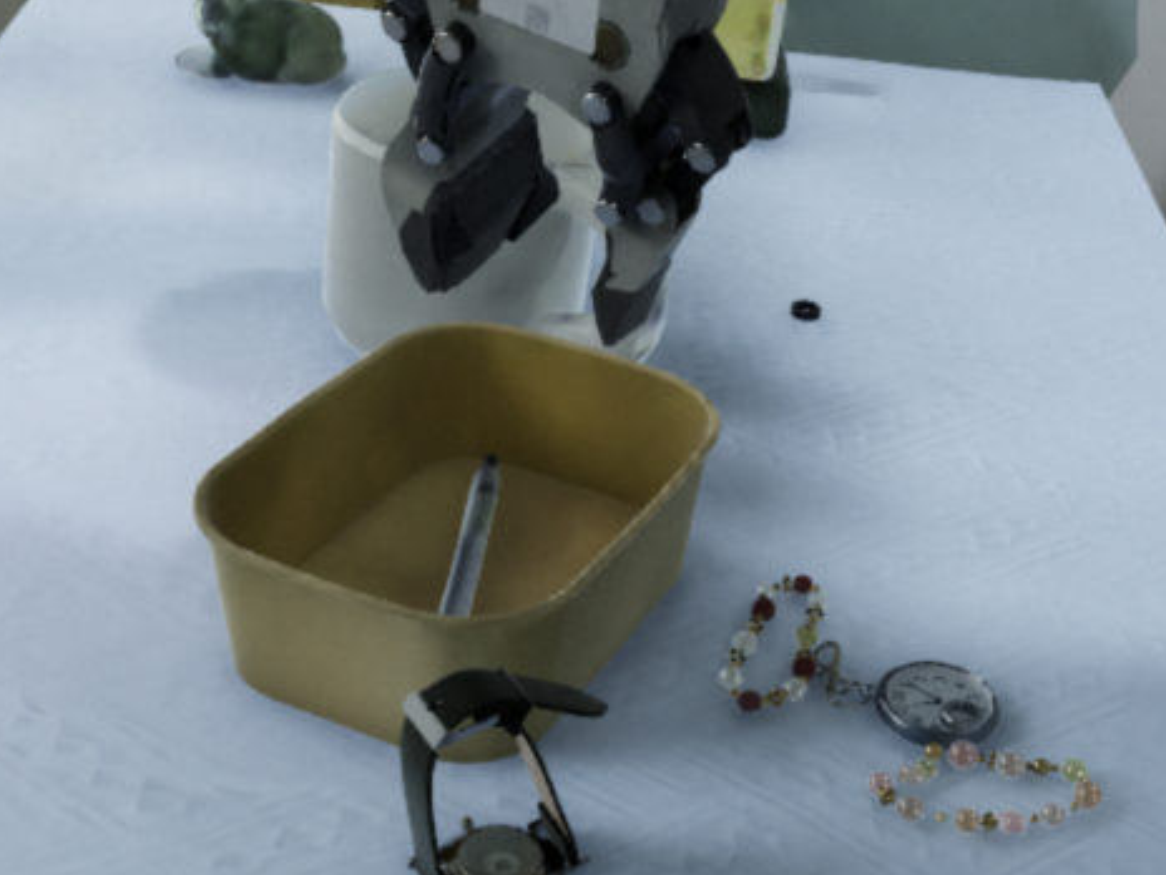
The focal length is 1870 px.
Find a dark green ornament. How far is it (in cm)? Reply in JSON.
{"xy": [255, 28], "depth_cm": 91.4}
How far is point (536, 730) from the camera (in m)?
0.560
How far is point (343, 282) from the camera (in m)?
0.712
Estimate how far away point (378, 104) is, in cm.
73.4
